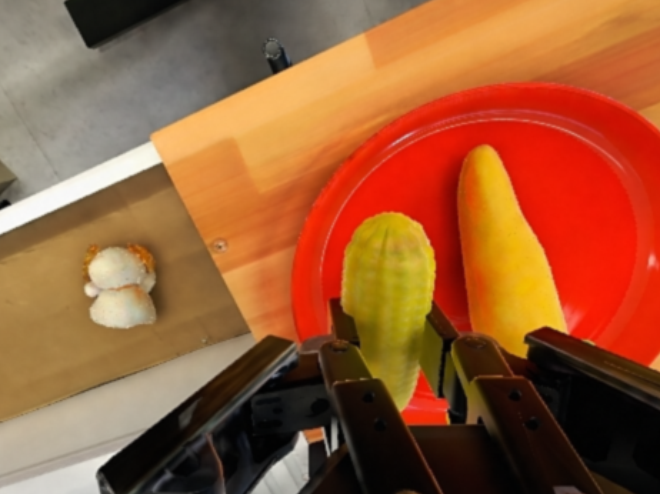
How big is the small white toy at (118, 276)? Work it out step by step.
Actual size ≈ 5.5 cm
Edge pixels: (118, 247), (120, 326)
Apparent size = √((120 − 118)² + (326 − 247)²) = 79 px
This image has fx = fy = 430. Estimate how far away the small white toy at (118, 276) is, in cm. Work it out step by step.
Distance = focal length × actual size / apparent size = 430 × 5.5 / 79 = 29.9 cm
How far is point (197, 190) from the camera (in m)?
0.208
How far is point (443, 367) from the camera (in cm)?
13.2
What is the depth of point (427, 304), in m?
0.144
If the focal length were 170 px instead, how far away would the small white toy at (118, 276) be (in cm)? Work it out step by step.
Distance = focal length × actual size / apparent size = 170 × 5.5 / 79 = 11.8 cm
